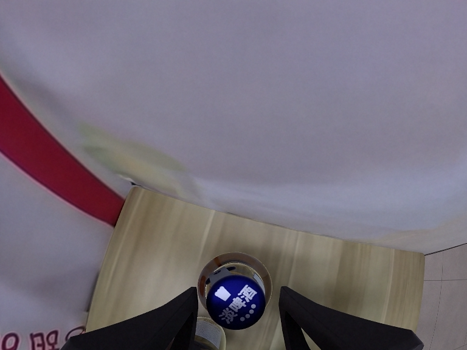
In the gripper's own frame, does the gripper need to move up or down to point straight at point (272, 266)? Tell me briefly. The gripper should go down.
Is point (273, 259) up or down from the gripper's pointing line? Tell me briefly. Go down.
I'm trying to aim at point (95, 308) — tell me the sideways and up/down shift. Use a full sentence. 236 millimeters to the left and 176 millimeters down should do it.
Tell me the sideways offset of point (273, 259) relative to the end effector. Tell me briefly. 57 millimeters to the right, roughly.
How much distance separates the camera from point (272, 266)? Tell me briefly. 291 millimeters or so.
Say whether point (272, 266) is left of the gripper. No.
